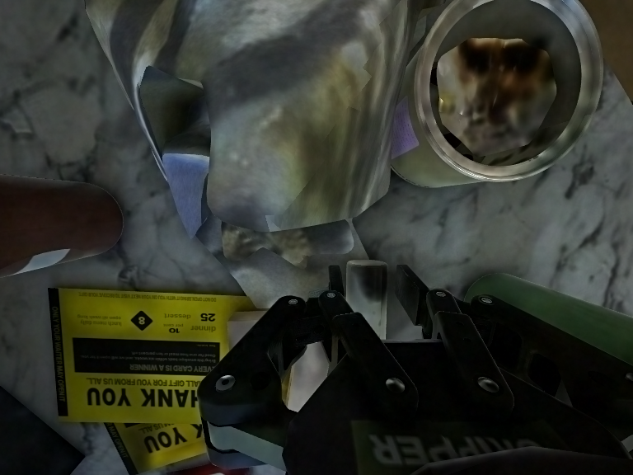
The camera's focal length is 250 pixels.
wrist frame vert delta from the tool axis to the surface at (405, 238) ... 2.1 centimetres up
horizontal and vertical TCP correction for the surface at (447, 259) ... 6.2 centimetres to the right / 0.5 centimetres up
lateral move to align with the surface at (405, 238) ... 3.1 centimetres to the right
